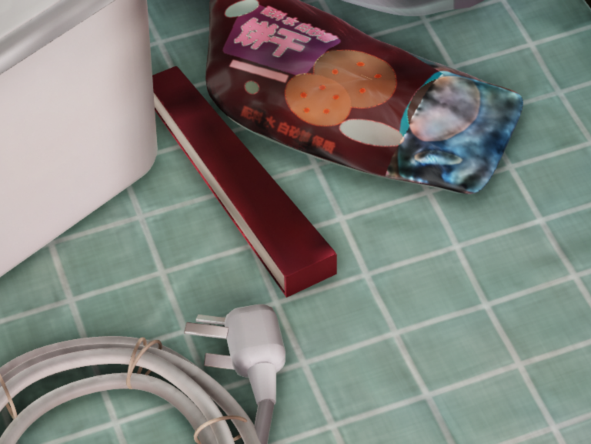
From this vantage point, how far off is the spot at pixel column 387, row 112 (cm)? Number only. 99.9
Can you tell how far the snack packet seen at column 375, row 85 is from the camera (cm)? Number only. 100.8
The spot at pixel column 387, row 112 from the snack packet seen at column 375, row 85, distance (cm)? Number only. 1.8
The dark red box seen at column 269, row 223 is how far from the camera (cm)? Number only. 95.7
